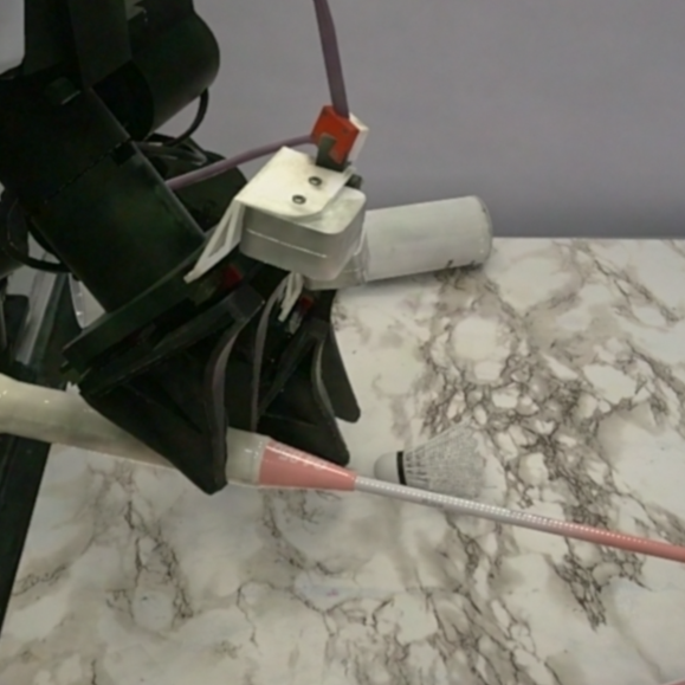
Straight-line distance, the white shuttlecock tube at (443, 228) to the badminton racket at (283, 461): 60.5cm.
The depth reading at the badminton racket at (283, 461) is 57.7cm.
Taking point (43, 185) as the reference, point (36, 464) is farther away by 41.9cm.
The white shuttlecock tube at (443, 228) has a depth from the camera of 114.6cm.
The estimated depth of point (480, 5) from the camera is 116.9cm.
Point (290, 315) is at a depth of 80.5cm.
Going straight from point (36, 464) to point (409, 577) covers 30.7cm.
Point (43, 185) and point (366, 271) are 30.9cm apart.
